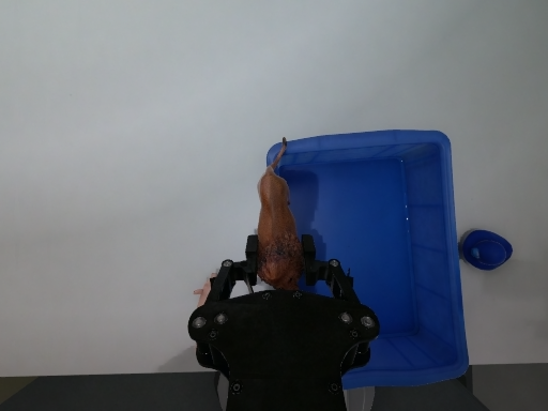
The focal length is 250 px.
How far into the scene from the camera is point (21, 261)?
316mm

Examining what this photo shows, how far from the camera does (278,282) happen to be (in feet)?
0.498

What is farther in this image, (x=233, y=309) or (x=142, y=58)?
(x=142, y=58)

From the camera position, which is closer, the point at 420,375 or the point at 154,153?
the point at 420,375

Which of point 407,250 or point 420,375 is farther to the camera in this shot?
point 407,250

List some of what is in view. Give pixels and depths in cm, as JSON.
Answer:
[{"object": "brown animal figurine", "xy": [272, 242], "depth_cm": 16.7}]

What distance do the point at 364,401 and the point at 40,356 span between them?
1076mm

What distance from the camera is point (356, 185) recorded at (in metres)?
0.310

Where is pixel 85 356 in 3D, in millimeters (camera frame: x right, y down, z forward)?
(-239, 192, 313)

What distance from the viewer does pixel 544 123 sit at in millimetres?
313

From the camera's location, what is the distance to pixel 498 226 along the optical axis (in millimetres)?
311

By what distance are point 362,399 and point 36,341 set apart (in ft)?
3.444

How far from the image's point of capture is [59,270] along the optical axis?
315 millimetres

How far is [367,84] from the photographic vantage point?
31.6 centimetres

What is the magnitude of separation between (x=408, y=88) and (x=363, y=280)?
0.251 metres

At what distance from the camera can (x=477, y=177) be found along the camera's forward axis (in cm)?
31.2

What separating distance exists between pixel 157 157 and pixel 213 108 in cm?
9.5

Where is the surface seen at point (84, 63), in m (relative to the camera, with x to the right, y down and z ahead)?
(-0.246, -0.184, 0.320)
